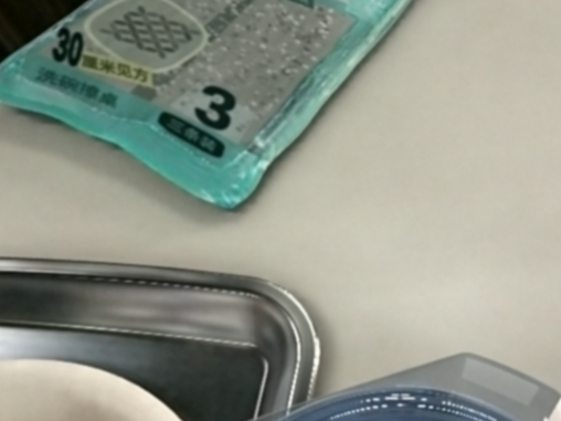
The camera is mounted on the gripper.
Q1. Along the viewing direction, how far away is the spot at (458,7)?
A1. 36.0 centimetres.

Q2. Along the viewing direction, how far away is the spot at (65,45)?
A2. 35.2 centimetres.

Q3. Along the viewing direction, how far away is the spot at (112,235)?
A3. 29.4 centimetres.

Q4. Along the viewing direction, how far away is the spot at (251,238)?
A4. 27.7 centimetres.

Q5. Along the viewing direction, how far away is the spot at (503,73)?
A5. 31.6 centimetres.

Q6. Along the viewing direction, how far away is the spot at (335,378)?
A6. 22.3 centimetres.

